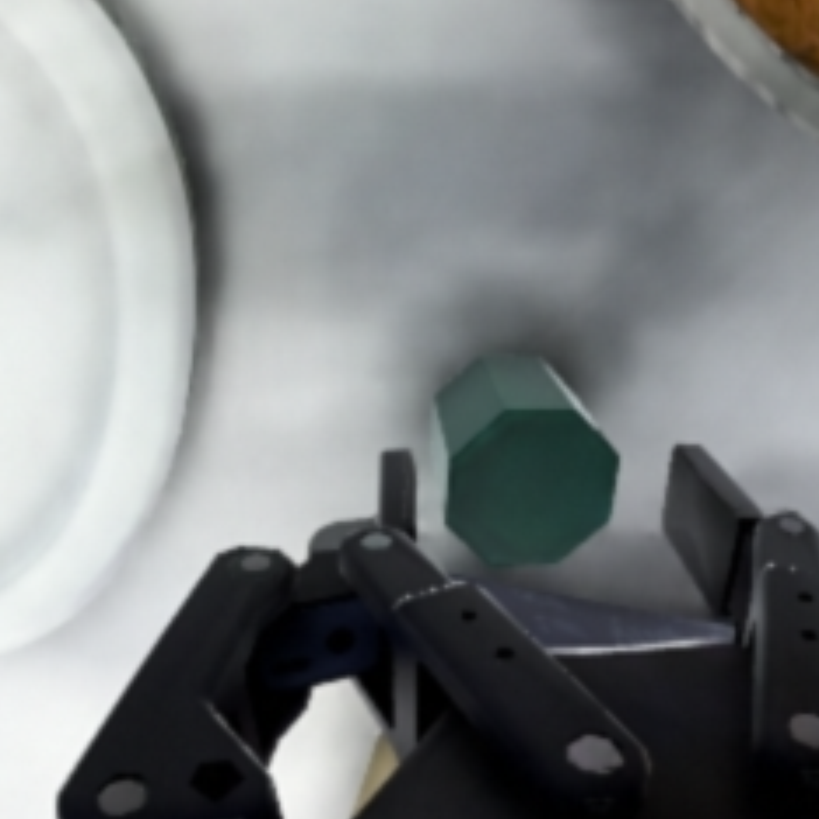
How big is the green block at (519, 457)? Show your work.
Actual size ≈ 3.8 cm
Edge pixels: (444, 518), (583, 406)
Size in the image = √((583 - 444)² + (518 - 406)²) = 179 px
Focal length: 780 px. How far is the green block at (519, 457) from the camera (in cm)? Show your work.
Distance from the camera = focal length × actual size / size in the image = 780 × 3.8 / 179 = 16.6 cm
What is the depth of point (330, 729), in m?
0.250
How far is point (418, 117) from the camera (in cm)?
16.5
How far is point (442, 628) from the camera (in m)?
0.095
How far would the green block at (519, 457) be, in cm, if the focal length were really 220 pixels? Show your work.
Distance from the camera = focal length × actual size / size in the image = 220 × 3.8 / 179 = 4.7 cm
